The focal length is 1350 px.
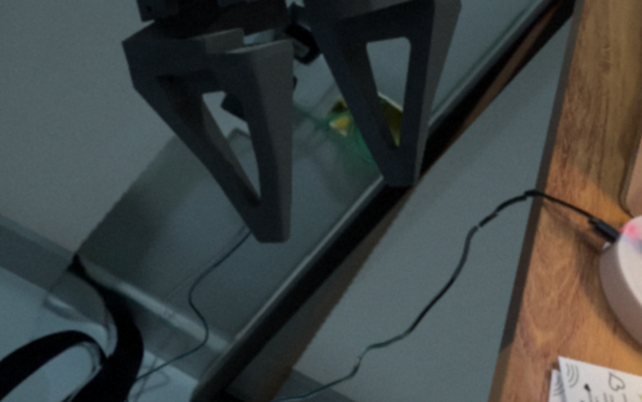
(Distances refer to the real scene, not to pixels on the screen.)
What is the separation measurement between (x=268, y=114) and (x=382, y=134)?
0.327 ft

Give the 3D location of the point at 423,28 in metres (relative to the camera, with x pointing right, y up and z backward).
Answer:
(0.040, 0.067, -0.524)

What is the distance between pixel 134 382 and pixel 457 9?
1036 millimetres

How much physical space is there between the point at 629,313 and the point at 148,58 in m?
0.412

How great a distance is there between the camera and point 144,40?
482 mm

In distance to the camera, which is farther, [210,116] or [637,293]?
[637,293]

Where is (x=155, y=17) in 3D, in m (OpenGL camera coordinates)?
(-0.060, 0.066, -0.488)

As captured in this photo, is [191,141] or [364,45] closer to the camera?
[191,141]

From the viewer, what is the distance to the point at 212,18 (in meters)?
0.501

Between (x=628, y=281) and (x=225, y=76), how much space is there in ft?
1.328

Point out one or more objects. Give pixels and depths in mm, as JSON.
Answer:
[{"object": "black power cable", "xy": [604, 232], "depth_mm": 818}]

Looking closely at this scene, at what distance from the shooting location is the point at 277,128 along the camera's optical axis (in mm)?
468

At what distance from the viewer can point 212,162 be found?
0.496m

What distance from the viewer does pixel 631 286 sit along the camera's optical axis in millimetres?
791

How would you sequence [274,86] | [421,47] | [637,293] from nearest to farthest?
[274,86] → [421,47] → [637,293]

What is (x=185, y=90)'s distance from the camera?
1.602 feet

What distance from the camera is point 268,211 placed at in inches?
19.28

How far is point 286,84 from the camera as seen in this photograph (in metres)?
0.464
